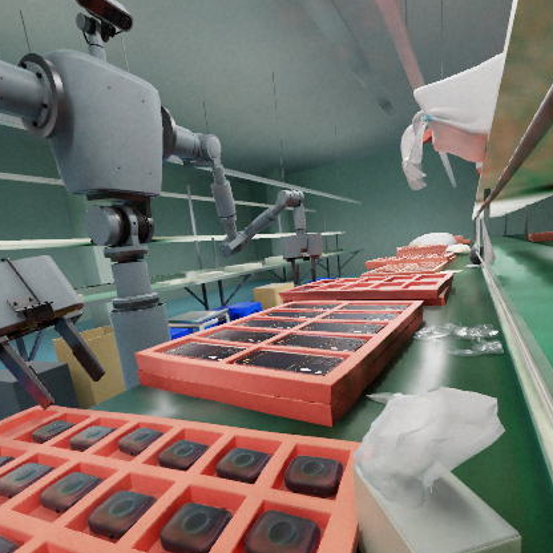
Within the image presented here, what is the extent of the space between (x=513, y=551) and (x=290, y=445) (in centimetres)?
20.0

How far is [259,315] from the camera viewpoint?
0.89m

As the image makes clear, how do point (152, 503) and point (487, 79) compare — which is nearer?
point (152, 503)

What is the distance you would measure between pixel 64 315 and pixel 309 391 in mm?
346

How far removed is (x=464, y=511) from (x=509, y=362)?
1.518 feet

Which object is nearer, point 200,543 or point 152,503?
point 200,543

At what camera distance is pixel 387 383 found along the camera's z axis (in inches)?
19.38

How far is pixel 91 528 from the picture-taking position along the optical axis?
236 millimetres

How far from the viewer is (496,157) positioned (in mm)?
986

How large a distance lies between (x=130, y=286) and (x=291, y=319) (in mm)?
512

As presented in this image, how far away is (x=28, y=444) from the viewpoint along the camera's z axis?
1.204ft

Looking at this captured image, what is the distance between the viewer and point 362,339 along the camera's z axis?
573 mm

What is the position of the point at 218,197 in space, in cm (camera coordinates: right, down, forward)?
(-22.3, -28.3, 136.3)

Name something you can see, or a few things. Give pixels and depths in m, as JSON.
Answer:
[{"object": "wipe", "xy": [438, 426], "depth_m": 0.139}, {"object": "white box", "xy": [452, 552], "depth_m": 0.136}]

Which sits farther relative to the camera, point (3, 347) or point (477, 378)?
point (477, 378)

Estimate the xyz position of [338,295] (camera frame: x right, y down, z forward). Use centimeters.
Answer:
(21.5, 8.3, 115.4)

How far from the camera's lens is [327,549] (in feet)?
0.62

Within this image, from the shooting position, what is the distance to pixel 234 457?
0.30 m
